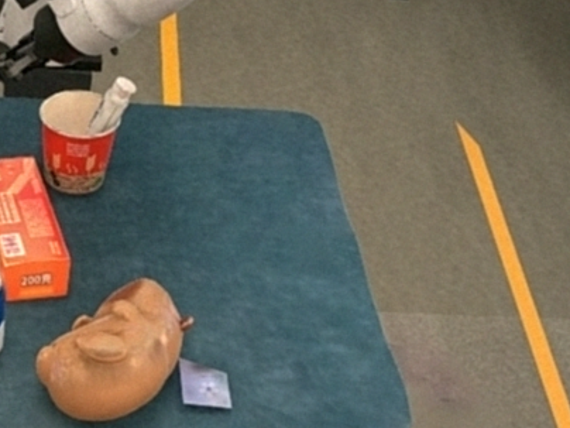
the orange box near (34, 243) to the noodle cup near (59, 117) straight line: 0.26 meters
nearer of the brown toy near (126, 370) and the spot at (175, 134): the brown toy near (126, 370)
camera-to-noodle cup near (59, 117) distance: 1.85 meters
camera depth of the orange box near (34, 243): 1.66 meters
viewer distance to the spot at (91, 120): 1.80 meters
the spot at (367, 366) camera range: 1.68 meters
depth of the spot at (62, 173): 1.81 meters
